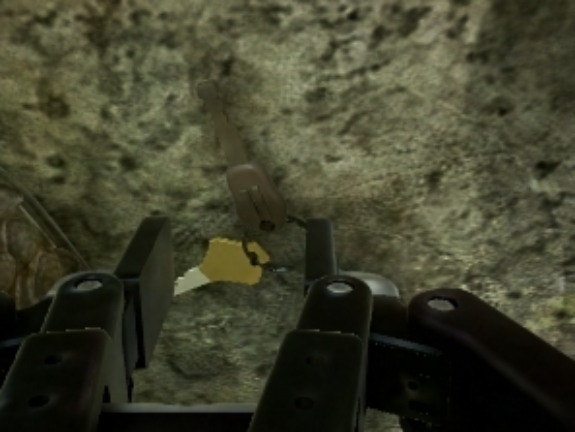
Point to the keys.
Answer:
(248,198)

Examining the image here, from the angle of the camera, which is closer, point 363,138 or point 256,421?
point 256,421

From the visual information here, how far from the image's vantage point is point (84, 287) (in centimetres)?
10.8

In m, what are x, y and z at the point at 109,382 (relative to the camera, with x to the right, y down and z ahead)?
(-0.026, 0.024, 0.087)

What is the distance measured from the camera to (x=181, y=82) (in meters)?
0.173

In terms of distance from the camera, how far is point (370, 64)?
166 millimetres

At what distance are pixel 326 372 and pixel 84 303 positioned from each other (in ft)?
0.155

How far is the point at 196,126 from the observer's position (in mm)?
184

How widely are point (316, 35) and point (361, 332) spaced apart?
9.5cm

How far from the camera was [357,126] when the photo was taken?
18.0 cm

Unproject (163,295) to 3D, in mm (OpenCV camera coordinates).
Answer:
(-30, 19, 143)

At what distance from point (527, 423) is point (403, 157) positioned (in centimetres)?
11.5

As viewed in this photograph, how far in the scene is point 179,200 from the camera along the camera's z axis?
205mm

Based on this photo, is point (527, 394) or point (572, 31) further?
point (572, 31)

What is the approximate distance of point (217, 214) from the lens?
20.8cm

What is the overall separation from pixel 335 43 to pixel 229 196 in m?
0.066

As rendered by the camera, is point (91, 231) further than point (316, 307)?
Yes

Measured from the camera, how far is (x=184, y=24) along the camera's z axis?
161 millimetres
